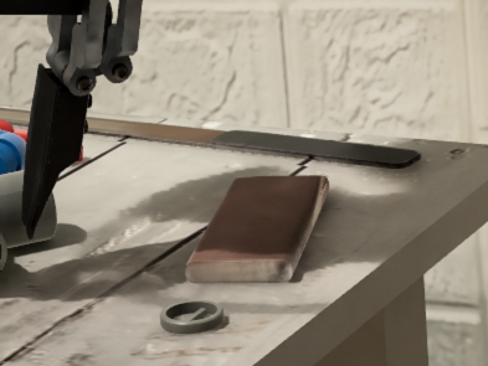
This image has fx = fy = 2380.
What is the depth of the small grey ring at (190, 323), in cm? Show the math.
True span ≈ 2.0 cm
Edges: (160, 316), (223, 316)
Span in the image = 223 - 160 = 63 px
Depth = focal length * true span / span in the image = 2380 * 2.0 / 63 = 75.6 cm
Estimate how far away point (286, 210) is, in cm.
85.9
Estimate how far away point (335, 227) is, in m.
0.862
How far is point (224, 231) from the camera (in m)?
0.841
